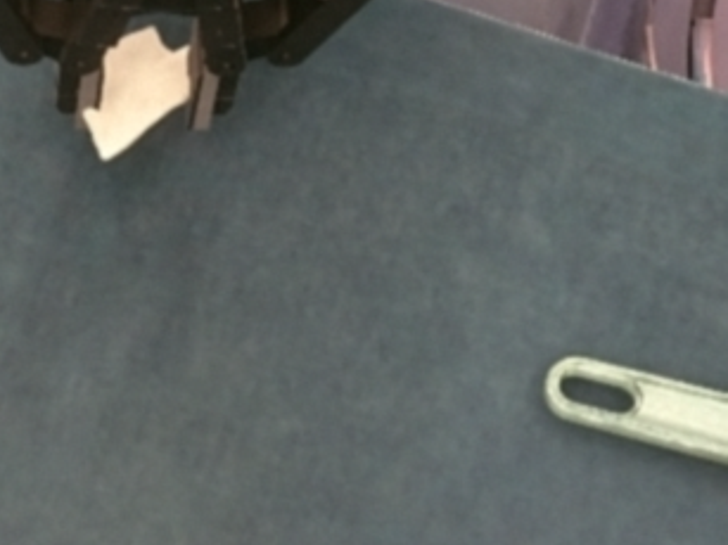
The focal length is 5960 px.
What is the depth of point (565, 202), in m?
1.91
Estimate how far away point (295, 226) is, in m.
1.90
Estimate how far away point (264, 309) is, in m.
1.89
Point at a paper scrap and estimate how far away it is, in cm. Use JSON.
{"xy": [143, 72], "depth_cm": 188.1}
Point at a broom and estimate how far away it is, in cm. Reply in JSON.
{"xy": [693, 427], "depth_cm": 186.8}
